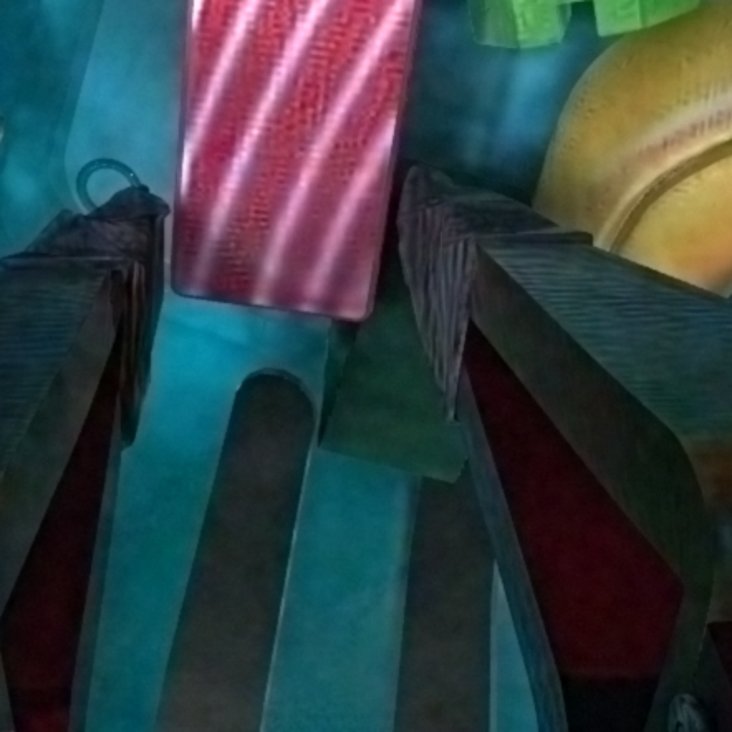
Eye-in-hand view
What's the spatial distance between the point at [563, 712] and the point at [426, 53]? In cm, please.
About 9.8 cm.

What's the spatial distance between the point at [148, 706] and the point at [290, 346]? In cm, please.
About 6.5 cm.

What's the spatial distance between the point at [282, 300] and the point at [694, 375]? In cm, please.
About 7.0 cm.

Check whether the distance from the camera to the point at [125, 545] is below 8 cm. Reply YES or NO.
NO

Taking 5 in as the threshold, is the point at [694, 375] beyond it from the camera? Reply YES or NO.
NO

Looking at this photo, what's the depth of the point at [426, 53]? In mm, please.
The camera is 173 mm from the point at [426, 53].

